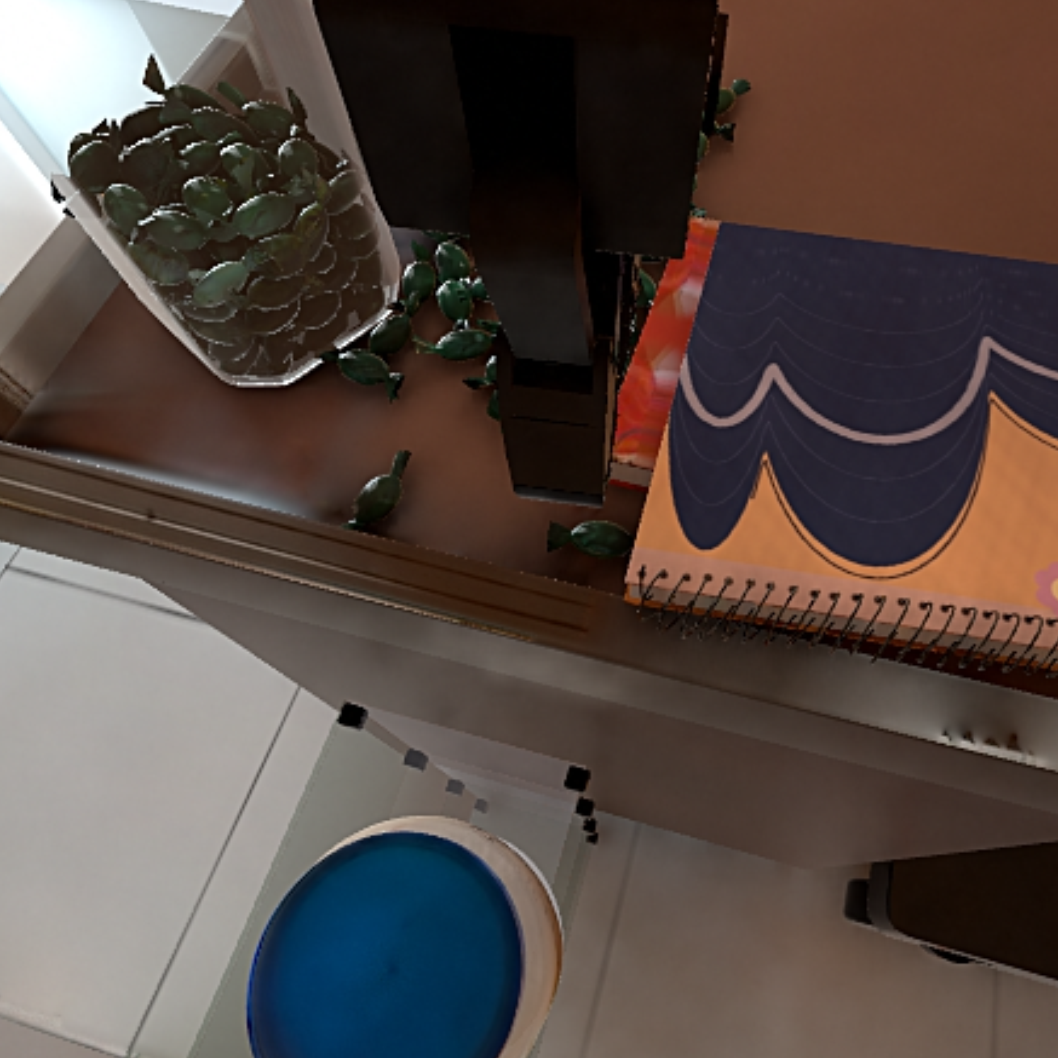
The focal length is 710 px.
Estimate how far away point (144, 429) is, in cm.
34.6
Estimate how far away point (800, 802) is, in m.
0.553
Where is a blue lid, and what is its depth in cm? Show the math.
Position in the image: (366, 1042)
Endpoints: (265, 927), (505, 1047)
Apparent size = sqrt((505 - 265)^2 + (1047 - 927)^2) = 268 px
Real size ≈ 11.9 cm
Depth = focal length * real size / apparent size = 710 * 11.9 / 268 = 31.5 cm
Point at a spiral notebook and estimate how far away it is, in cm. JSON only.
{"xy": [911, 487], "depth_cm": 28.8}
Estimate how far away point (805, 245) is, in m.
0.344
